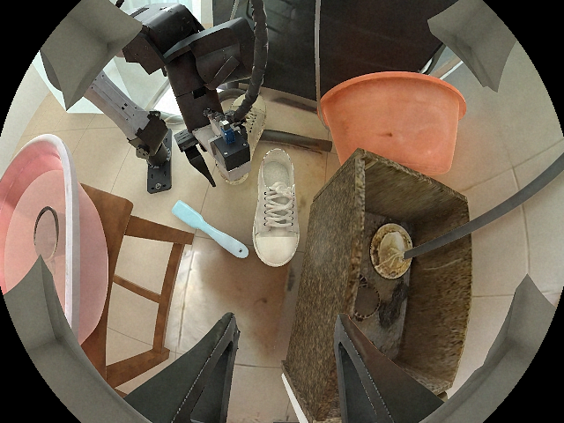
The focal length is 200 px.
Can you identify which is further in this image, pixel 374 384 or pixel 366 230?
pixel 366 230

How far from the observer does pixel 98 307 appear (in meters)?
0.125

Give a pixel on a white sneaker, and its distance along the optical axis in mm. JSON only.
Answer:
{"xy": [274, 209], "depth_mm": 398}

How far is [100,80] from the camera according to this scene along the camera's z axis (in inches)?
7.94

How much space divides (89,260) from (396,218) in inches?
24.77

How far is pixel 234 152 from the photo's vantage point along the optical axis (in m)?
0.187

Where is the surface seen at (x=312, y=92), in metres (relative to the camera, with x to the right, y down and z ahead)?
(0.090, -0.353, 0.518)

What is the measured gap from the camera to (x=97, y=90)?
0.206 m

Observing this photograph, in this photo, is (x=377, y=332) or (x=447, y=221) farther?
(x=377, y=332)

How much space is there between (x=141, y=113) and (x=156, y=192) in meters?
0.210

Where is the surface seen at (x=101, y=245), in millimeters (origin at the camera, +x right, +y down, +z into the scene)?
(-188, 35, 148)

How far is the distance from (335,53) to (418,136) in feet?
0.968

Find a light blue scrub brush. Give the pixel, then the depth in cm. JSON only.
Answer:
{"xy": [189, 217], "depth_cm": 42.4}

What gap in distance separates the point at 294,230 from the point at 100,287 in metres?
0.365

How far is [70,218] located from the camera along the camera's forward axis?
87 mm

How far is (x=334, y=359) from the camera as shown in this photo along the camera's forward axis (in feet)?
0.669

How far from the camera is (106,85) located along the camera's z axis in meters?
0.218

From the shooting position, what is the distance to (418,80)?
24.4 cm

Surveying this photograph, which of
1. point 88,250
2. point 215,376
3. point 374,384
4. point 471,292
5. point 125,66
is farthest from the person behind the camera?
point 125,66
